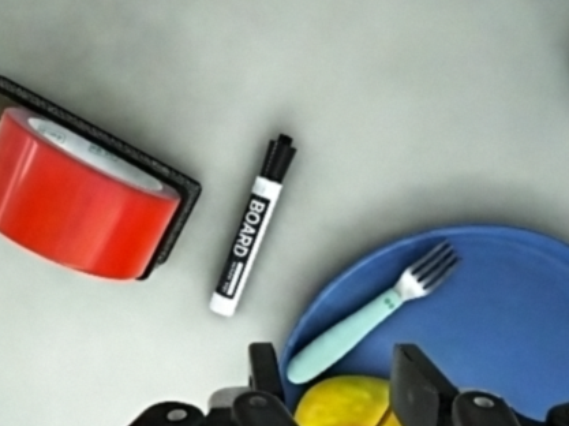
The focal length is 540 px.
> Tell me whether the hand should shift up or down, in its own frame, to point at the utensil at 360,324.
You'd move down.
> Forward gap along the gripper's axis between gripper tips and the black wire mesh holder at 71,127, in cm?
Approx. 14.1 cm.
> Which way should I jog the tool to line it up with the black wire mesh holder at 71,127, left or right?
Left!
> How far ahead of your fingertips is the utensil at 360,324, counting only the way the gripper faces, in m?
The utensil at 360,324: 0.172 m.
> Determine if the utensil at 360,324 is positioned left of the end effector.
no
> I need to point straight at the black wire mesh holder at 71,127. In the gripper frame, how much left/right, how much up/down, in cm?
Go 11.6 cm to the left and 7.4 cm up.
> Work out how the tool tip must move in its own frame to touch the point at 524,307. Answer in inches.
Measured from the fingertips in the gripper's frame, the point at 524,307 lies 6.3 in to the right, 1.5 in down and 6.9 in forward.
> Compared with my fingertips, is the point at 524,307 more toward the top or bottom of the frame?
The point at 524,307 is nearer the top of the frame than the fingertips.
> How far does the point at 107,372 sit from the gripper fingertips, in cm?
24.6 cm, roughly.
